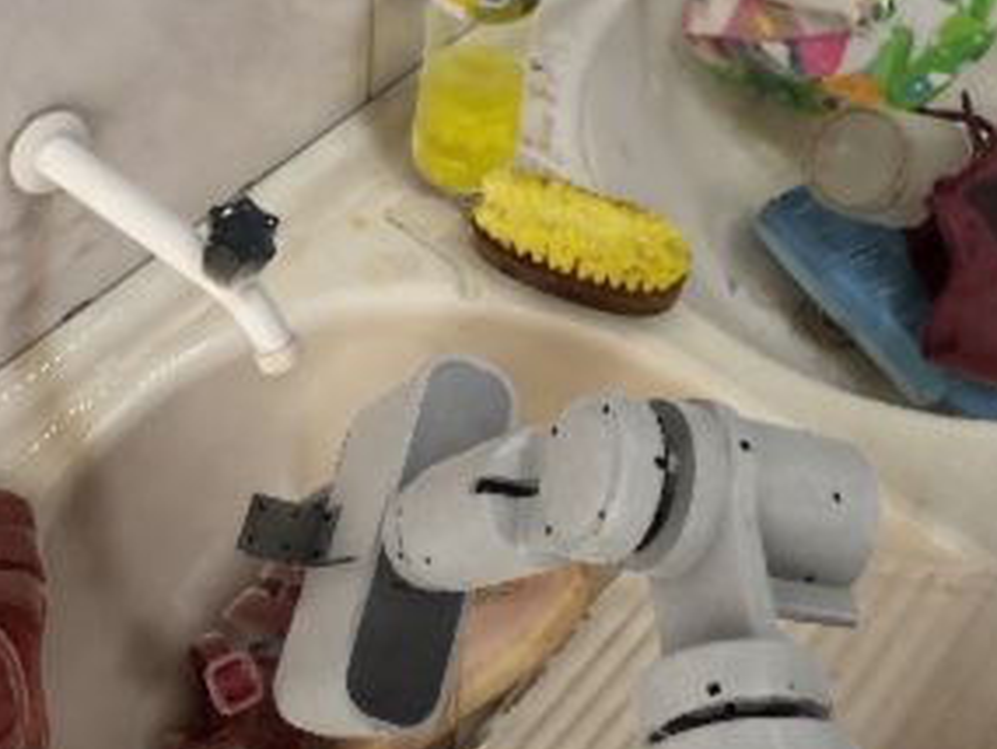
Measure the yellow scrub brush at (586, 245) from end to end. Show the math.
Physical span ≈ 12.4 cm
Edges: (469, 209), (687, 276)
Apparent span = √((687 - 469)² + (276 - 209)²) = 228 px
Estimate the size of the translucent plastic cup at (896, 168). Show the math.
Physical span ≈ 9.5 cm
Edges: (804, 150), (947, 179)
Apparent span = √((947 - 804)² + (179 - 150)²) = 146 px
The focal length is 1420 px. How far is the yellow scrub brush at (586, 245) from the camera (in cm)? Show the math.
Depth = focal length · physical span / apparent span = 1420 · 12.4 / 228 = 77.2 cm
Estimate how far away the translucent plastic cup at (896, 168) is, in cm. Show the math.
Depth = focal length · physical span / apparent span = 1420 · 9.5 / 146 = 92.4 cm
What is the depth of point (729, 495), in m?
0.461
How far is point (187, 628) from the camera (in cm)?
78.0
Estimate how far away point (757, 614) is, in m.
0.437
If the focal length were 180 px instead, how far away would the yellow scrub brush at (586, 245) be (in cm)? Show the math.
Depth = focal length · physical span / apparent span = 180 · 12.4 / 228 = 9.8 cm
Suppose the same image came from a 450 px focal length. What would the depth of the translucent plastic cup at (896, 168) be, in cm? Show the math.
Depth = focal length · physical span / apparent span = 450 · 9.5 / 146 = 29.3 cm
